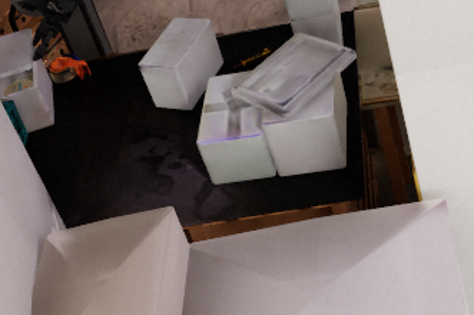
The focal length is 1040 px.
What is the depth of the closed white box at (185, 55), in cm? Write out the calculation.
Actual span ≈ 35.4 cm
Edge pixels: (154, 103), (209, 20)
Apparent span = √((209 − 154)² + (103 − 20)²) = 100 px
Depth = focal length × actual span / apparent span = 1040 × 35.4 / 100 = 368.2 cm
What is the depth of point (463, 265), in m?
2.802
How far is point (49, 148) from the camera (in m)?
3.681
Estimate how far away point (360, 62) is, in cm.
366.3
